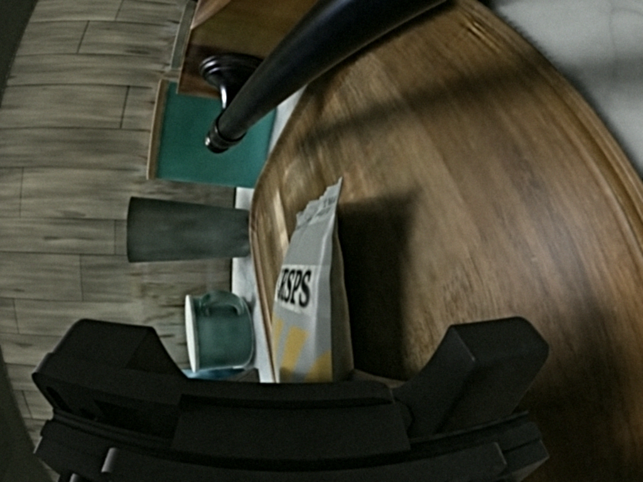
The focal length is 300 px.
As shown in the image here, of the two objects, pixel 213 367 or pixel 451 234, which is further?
pixel 213 367

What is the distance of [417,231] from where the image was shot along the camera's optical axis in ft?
0.455

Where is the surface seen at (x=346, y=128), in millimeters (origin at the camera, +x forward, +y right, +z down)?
(192, 16, -75)

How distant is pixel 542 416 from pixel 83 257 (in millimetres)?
550

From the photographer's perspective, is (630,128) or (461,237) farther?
(461,237)

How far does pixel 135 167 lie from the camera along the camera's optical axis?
410 millimetres

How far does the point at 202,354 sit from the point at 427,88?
0.374 metres

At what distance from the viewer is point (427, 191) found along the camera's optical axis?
0.133 meters

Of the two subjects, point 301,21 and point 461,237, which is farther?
point 461,237

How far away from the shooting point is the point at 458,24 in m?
0.109

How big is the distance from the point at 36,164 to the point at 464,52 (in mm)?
560

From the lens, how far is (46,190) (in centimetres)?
33.4

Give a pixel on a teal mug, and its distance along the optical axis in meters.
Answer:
[193,352], 0.348 meters

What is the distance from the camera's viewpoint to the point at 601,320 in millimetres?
64

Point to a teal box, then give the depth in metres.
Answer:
(150, 176), 0.305 metres

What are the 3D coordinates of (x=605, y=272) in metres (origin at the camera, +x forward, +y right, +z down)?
(0.064, 0.088, 0.010)

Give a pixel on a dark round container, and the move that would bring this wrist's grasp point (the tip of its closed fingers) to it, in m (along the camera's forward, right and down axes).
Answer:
(174, 220), offset (0.190, -0.169, -0.095)

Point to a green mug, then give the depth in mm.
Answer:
(219, 339), 362 mm

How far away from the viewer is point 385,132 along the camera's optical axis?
0.520 ft

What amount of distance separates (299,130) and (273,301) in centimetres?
16.7

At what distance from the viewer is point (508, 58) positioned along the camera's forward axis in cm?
9.0
